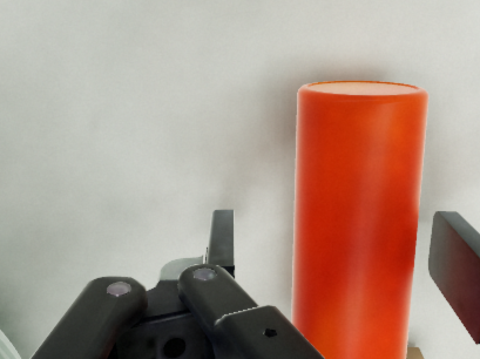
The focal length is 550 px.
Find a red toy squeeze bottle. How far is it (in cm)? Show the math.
Location: (362, 228)
Edges: (293, 218), (417, 222)
Apparent size = sqrt((417 - 293)^2 + (222 - 218)^2) = 124 px
Physical size: about 3.4 cm
Depth = focal length * physical size / apparent size = 550 * 3.4 / 124 = 15.1 cm
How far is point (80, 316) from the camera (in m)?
0.107
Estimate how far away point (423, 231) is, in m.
0.185
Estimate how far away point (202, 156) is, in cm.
18.0
